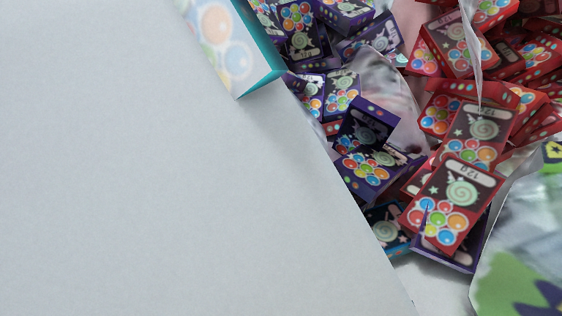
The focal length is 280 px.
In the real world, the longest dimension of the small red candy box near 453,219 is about 75 millimetres.
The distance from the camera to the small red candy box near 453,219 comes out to 230 millimetres.
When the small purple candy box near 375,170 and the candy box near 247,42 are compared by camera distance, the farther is the small purple candy box.
